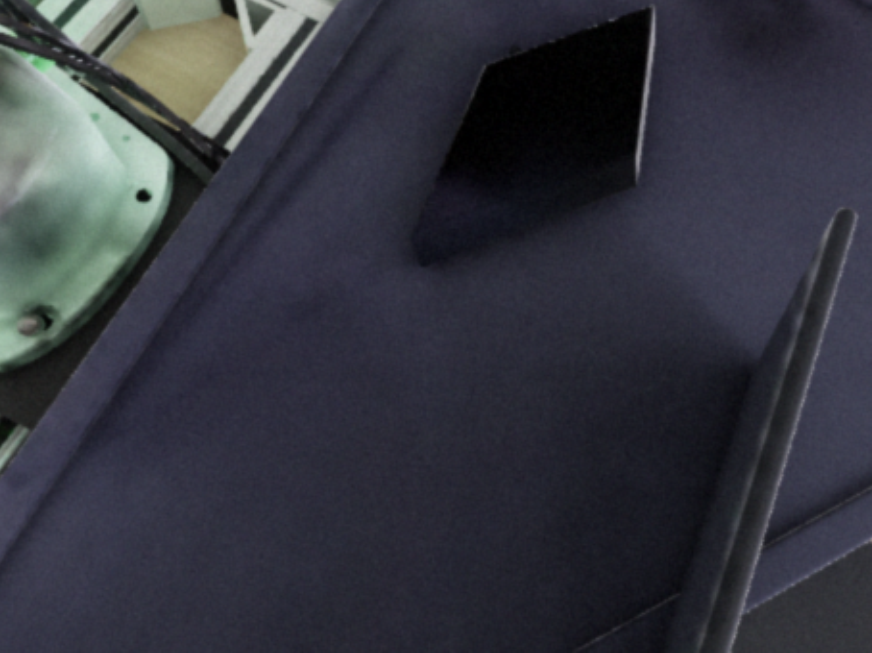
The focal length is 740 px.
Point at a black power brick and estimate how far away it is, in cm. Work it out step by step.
Position in the image: (532, 168)
Opposite edges: (508, 58), (566, 213)
Size in the image = sqrt((566 - 508)**2 + (213 - 58)**2) = 165 px
True size ~ 7.5 cm
Depth = focal length * true size / size in the image = 740 * 7.5 / 165 = 33.6 cm
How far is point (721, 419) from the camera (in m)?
0.30
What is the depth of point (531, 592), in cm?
26.6
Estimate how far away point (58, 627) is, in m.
0.24
